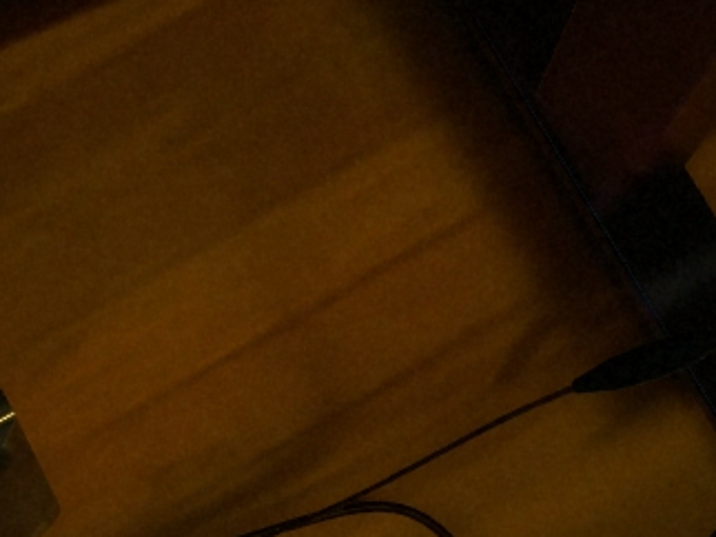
how far away is point (537,478) from the camera in this shot
Answer in m. Round it. 1.5m, roughly.
Give me the range from the camera to point (703,147). Answer in m. Round it. It's roughly 1.5m from the lens.
Looking at this photo, what's the depth of point (433,513)? Answer in m. Round it. 1.5m, roughly.
please estimate depth for point (198,404)
Answer in m. Round it. About 1.5m from the camera.
What is the distance between the camera and point (205,418)? Answer in m. Round it. I'd say 1.5m.
Find the distance between point (85,203) and the camera. Answer in m. Round it. The camera is 1.5m from point (85,203).
